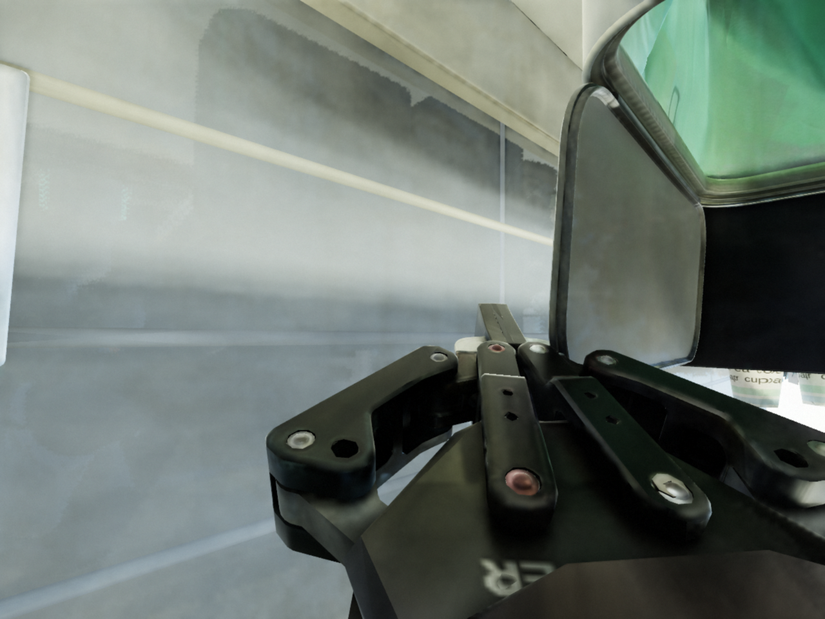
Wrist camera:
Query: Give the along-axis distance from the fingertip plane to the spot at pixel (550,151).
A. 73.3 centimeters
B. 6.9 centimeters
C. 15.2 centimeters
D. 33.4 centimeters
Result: D
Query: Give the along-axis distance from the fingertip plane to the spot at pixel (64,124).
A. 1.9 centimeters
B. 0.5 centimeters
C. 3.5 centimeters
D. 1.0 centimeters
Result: C
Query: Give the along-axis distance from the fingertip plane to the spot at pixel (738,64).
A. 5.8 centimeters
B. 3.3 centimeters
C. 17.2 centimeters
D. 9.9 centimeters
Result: C
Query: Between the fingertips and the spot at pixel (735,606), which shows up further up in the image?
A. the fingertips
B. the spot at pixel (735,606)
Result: A
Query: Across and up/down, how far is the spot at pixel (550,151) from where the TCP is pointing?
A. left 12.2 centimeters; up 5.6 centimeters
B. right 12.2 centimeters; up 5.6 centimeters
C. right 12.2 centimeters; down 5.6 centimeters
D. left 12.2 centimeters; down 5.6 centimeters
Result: B
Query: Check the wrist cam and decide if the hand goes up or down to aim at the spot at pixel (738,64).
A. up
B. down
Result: A
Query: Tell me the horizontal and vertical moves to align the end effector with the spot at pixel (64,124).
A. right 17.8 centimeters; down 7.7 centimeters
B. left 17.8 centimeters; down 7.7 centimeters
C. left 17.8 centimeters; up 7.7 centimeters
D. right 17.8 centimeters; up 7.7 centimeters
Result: C
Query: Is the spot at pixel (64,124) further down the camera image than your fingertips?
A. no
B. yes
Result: A
